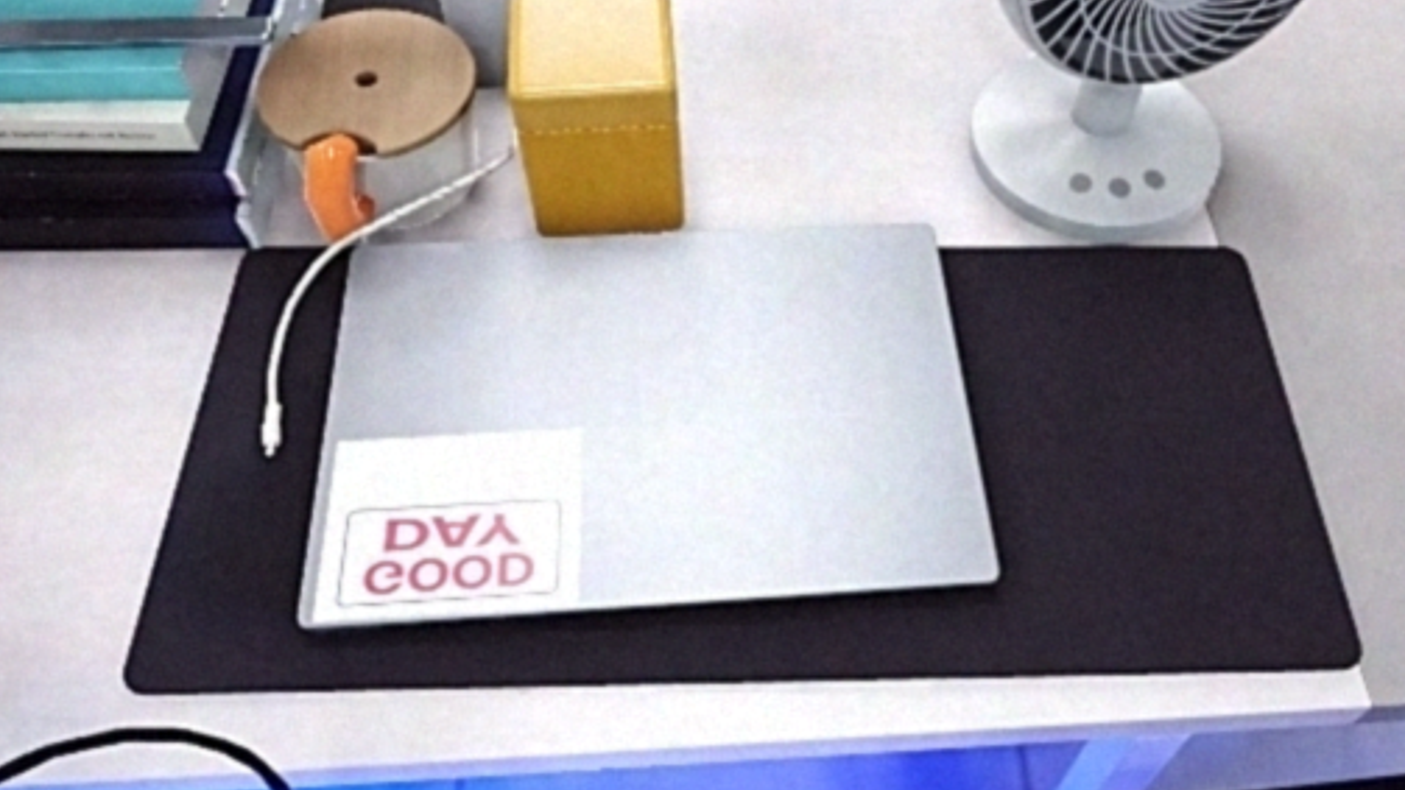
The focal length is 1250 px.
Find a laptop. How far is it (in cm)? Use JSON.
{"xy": [590, 436], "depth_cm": 65.5}
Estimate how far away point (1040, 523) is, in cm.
65.3
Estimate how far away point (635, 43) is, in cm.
68.0
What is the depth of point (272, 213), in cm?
75.2
